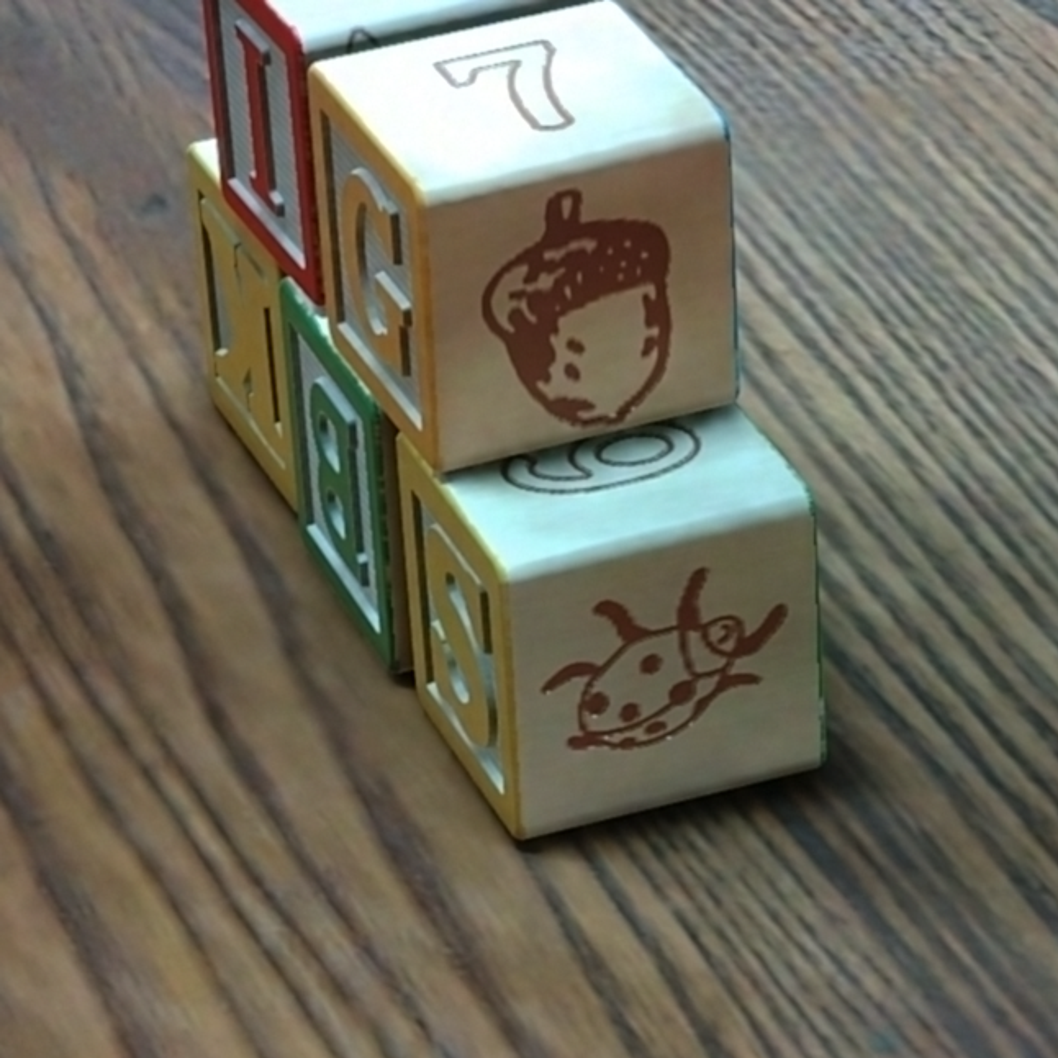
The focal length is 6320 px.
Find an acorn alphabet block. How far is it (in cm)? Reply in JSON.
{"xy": [519, 174], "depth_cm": 55.9}
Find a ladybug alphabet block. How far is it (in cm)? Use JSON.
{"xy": [574, 623], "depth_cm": 56.3}
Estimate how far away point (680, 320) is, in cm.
57.2
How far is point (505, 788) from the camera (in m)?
0.57
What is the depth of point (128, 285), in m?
0.67
